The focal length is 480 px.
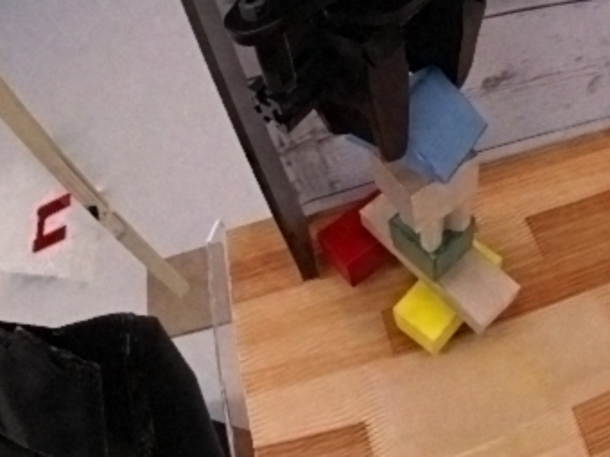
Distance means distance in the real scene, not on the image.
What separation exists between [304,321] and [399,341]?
57 mm

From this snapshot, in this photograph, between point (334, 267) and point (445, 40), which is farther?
point (334, 267)

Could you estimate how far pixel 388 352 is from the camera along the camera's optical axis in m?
0.26

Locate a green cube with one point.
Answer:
[400,233]

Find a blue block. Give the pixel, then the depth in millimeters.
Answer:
(438, 115), 141 millimeters

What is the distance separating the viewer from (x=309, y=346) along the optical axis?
269mm

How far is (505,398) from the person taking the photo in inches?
8.85

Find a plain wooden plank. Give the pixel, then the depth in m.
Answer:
(469, 289), 0.217 m

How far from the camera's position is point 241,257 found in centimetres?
31.3

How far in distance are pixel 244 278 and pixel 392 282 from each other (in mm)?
94

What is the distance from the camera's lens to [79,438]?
257mm

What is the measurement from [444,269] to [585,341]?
3.95 inches

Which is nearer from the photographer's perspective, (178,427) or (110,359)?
(110,359)

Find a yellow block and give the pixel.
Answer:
(417,312)

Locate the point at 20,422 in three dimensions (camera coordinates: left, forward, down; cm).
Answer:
(19.3, 26.3, 12.8)

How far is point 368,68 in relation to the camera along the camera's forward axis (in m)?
0.10

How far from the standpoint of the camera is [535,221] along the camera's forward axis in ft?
0.89

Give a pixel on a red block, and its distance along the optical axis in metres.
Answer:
[359, 264], 0.261 metres

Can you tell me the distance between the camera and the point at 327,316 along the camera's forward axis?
10.87 inches

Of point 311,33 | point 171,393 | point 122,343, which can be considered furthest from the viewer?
point 171,393

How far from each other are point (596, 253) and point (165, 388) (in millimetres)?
438

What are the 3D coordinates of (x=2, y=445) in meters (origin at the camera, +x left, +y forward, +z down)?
(0.222, 0.272, 0.155)
